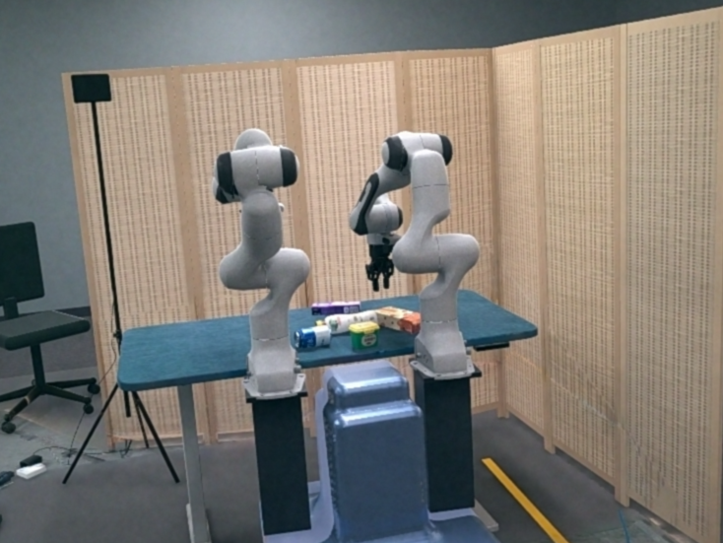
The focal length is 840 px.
(1) How far is the purple box located at column 351, row 307 from where the picture was taken, in m? Roughly is fine.
Solution: about 3.2 m
(2) In this picture, how far from the camera is the lamp stand located at column 81, row 89, in m? Roughly is fine.
Solution: about 3.3 m
(3) How far is the spot at pixel column 163, row 181 from me, looking through this camera, in m? Roughly is fine.
Solution: about 3.7 m
